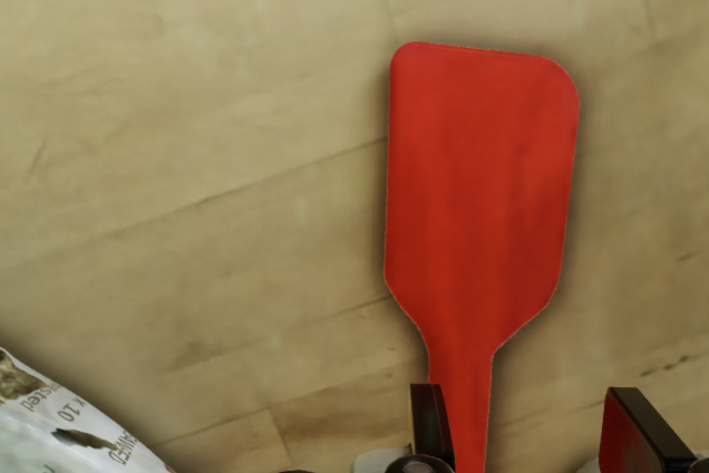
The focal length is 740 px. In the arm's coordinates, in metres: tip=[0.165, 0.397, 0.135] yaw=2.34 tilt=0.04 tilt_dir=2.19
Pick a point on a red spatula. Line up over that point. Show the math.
Red spatula: pixel (491, 123)
Where the gripper would land: (475, 328)
Error right in the picture: about 0.001 m
Error up in the picture: about 0.062 m
Picture right, in the arm's axes = (cos(yaw), sin(yaw)) = (cos(2.34), sin(2.34)) = (-0.696, 0.718)
Picture up, in the arm's axes = (-sin(yaw), cos(yaw)) = (-0.718, -0.696)
Move = error right * picture right + error up * picture up = 0.001 * (-0.696, 0.718) + 0.062 * (-0.718, -0.696) = (-0.045, -0.042) m
Goal = tip + move = (0.165, 0.397) + (-0.045, -0.042) = (0.120, 0.355) m
Length of the move = sqrt((-0.045)^2 + (-0.042)^2) = 0.062 m
Already lined up (within 0.02 m)? 0.062 >= 0.02, so no
